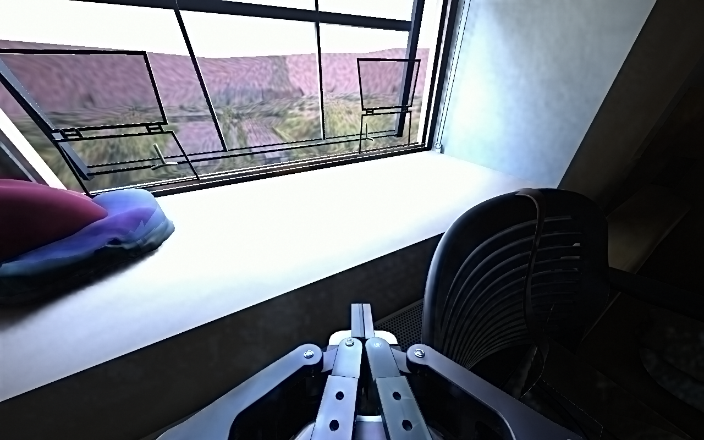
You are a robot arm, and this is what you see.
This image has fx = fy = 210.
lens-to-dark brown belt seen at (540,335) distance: 32.6cm
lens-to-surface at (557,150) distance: 56.3cm
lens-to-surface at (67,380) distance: 22.7cm
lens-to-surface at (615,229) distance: 57.4cm
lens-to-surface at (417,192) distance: 58.2cm
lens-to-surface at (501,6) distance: 59.6cm
